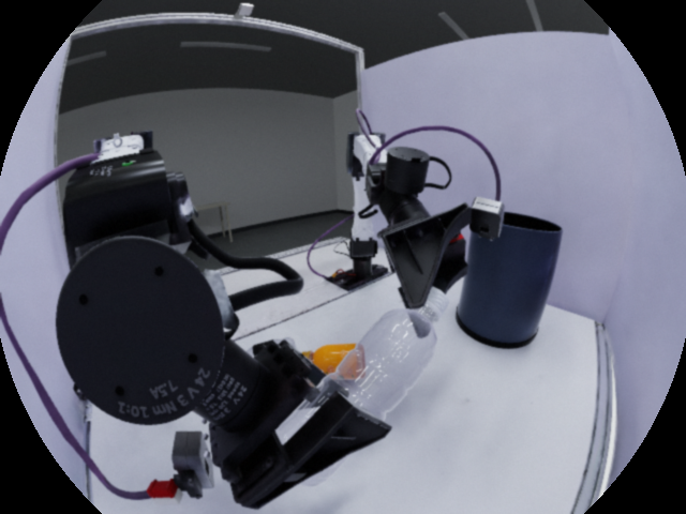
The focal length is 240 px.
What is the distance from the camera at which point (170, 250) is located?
0.061m

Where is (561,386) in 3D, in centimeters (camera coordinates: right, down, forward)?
(42.1, 24.9, 28.4)

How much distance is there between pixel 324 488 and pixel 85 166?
1.316 feet

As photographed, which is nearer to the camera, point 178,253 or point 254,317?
point 178,253

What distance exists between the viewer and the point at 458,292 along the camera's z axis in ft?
2.234

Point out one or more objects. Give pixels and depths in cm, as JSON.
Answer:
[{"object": "dark bin", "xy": [500, 273], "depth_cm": 40.3}]

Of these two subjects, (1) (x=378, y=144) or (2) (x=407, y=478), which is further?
(1) (x=378, y=144)

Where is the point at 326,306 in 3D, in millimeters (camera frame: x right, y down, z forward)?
(-45, 136, 652)

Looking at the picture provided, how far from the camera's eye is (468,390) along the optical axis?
0.344 metres

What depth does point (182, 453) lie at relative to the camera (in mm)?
110

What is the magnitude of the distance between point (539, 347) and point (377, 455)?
17.01 inches

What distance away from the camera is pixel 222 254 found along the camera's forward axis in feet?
0.437

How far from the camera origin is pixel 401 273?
0.229m

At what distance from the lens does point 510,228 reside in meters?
0.369

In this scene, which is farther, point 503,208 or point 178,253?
point 503,208

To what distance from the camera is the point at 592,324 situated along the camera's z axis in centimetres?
40.8

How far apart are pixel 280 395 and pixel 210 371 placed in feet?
0.248

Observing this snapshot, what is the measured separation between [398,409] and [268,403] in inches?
11.61
